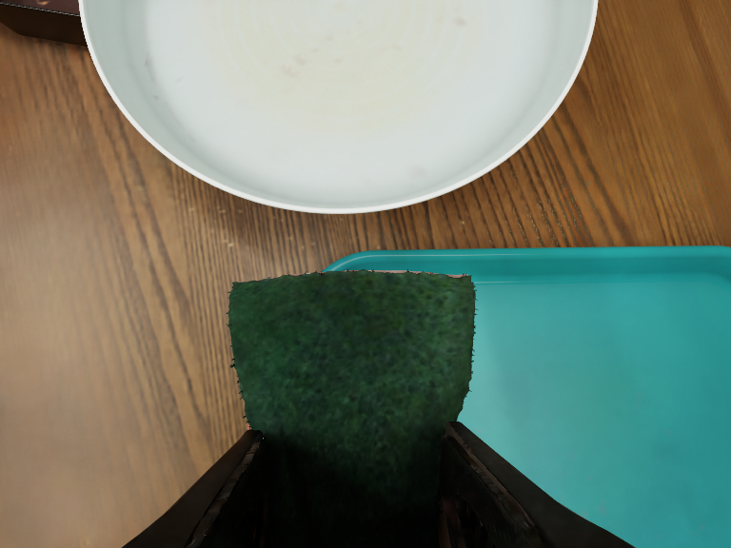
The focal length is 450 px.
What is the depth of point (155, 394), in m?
0.263
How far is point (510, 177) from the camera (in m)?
0.291
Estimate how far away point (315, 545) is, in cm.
8.8
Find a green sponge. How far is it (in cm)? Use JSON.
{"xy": [322, 381], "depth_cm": 9.0}
